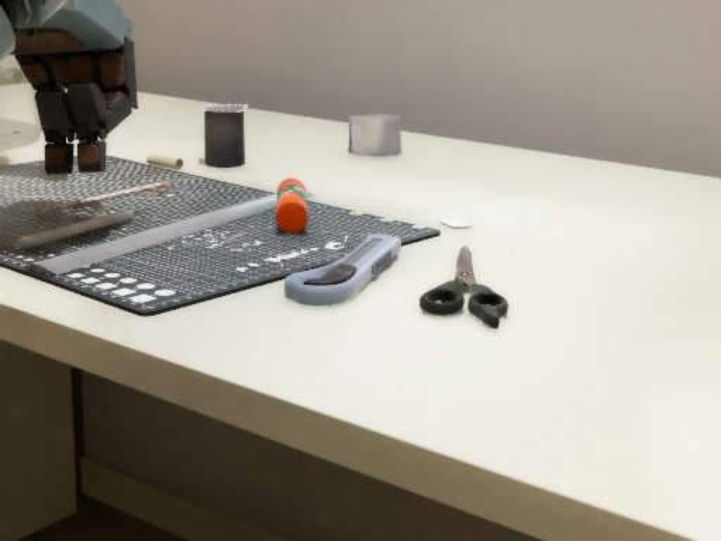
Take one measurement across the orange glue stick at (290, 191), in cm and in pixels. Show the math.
Physical size ~ 2.3 cm
Edges: (277, 191), (305, 191)
Apparent size = 305 - 277 = 28 px
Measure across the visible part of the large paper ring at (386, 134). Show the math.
Physical size ~ 5.8 cm
Edges: (349, 135), (401, 135)
Apparent size = 401 - 349 = 52 px
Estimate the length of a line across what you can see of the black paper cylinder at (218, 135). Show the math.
Physical size ~ 4.0 cm
Edges: (204, 135), (244, 135)
Apparent size = 244 - 204 = 40 px
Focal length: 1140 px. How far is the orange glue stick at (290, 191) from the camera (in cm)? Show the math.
Depth = focal length * physical size / apparent size = 1140 * 2.3 / 28 = 93.6 cm
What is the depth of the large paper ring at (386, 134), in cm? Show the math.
Depth = focal length * physical size / apparent size = 1140 * 5.8 / 52 = 127.2 cm
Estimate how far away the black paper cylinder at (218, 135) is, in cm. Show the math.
Depth = focal length * physical size / apparent size = 1140 * 4.0 / 40 = 114.0 cm
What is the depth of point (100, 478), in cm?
198.0
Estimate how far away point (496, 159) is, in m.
1.236
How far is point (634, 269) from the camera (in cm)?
82.9
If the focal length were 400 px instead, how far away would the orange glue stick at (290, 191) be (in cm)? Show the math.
Depth = focal length * physical size / apparent size = 400 * 2.3 / 28 = 32.9 cm
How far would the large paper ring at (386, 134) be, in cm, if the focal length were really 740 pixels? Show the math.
Depth = focal length * physical size / apparent size = 740 * 5.8 / 52 = 82.5 cm
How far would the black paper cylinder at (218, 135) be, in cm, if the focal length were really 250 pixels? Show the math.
Depth = focal length * physical size / apparent size = 250 * 4.0 / 40 = 25.0 cm
